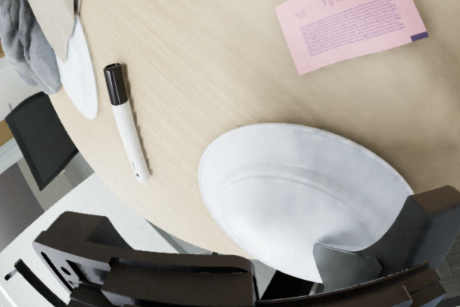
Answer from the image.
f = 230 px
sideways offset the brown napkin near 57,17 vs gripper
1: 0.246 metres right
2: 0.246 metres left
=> 2
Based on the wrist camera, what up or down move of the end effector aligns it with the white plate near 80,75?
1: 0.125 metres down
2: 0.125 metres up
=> 2
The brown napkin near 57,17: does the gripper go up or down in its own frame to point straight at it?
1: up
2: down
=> 1
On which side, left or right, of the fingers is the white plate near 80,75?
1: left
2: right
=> 1
